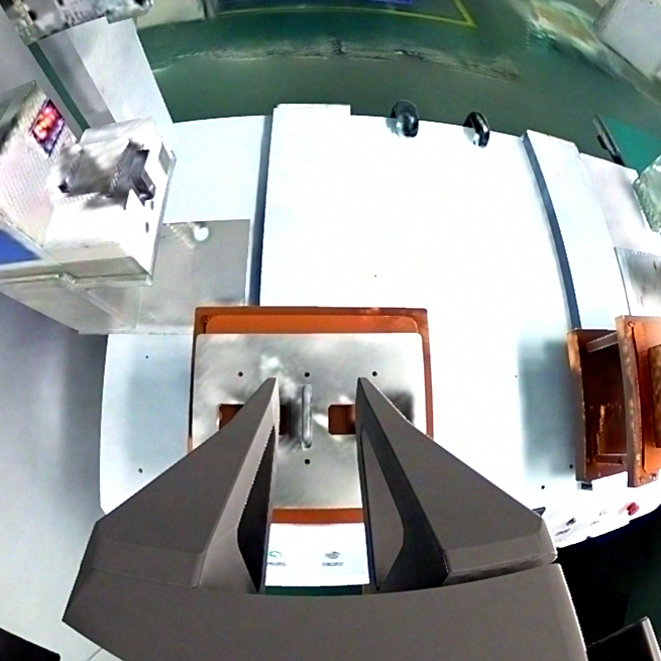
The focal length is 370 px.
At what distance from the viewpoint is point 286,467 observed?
8.18 inches

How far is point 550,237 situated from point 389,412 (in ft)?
1.904

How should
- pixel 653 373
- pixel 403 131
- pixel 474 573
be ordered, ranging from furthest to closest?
pixel 403 131, pixel 653 373, pixel 474 573

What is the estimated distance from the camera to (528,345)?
473 millimetres

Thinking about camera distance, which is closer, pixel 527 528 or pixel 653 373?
pixel 527 528

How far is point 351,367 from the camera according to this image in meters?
0.225

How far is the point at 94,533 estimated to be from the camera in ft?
0.134

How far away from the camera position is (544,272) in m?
0.505

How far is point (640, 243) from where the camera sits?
541 millimetres

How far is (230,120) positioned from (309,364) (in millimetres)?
521

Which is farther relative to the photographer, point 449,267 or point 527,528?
point 449,267

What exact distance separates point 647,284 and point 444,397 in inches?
18.60

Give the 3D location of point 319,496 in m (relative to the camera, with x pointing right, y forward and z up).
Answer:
(-0.006, 0.205, -0.097)

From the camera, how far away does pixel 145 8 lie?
0.460 ft

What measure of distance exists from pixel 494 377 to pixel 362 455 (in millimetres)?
414

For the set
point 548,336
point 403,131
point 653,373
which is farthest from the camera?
point 403,131

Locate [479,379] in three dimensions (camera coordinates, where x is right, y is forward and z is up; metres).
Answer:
(0.195, 0.458, -0.064)

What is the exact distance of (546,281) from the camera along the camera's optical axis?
0.501m

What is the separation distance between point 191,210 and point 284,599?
0.545m

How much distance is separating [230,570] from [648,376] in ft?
1.512

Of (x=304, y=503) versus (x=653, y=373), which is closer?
(x=304, y=503)

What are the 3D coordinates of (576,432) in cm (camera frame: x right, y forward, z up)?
(32.9, 40.9, -13.3)

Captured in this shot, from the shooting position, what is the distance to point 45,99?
19.9cm
